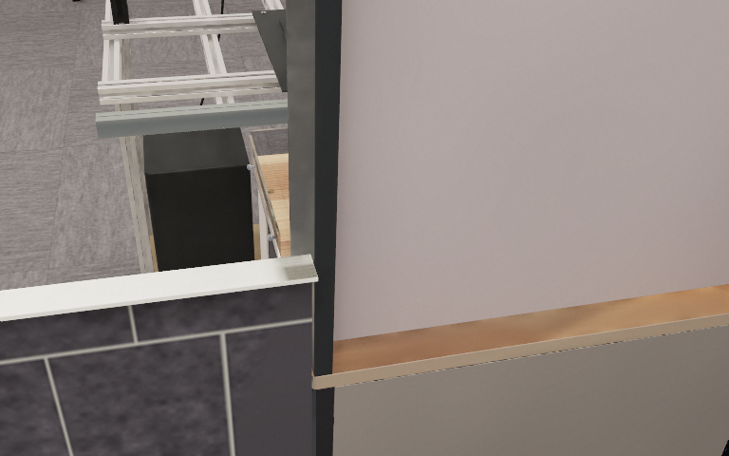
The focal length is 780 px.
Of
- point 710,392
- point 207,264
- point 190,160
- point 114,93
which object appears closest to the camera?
point 710,392

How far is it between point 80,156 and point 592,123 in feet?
5.413

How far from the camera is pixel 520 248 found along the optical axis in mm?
521

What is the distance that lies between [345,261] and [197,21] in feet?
2.110

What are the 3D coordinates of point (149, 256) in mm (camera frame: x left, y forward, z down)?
(338, 1223, 44)

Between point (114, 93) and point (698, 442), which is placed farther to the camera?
point (114, 93)

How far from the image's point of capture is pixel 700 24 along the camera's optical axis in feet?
1.494

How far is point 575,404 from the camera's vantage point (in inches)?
23.01

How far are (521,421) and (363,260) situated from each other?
191mm

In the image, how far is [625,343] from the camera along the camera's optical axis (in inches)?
21.97

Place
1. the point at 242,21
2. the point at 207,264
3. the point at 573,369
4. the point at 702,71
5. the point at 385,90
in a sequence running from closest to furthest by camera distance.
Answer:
the point at 385,90, the point at 702,71, the point at 573,369, the point at 242,21, the point at 207,264

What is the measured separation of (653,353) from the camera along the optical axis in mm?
573

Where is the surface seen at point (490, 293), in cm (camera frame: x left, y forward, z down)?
(-8.7, 53.8, 4.5)

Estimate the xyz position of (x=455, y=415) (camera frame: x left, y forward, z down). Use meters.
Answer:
(-0.065, 0.557, 0.134)

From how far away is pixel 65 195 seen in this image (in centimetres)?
175.2

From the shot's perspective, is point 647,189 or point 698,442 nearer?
point 647,189

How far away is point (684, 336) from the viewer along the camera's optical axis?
1.873ft

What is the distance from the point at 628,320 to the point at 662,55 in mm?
194

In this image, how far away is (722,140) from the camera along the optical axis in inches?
20.12

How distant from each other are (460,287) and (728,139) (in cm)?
20.1

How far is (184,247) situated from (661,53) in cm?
94.3

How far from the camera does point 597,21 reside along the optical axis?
0.437m

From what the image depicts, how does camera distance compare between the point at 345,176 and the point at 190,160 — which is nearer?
the point at 345,176
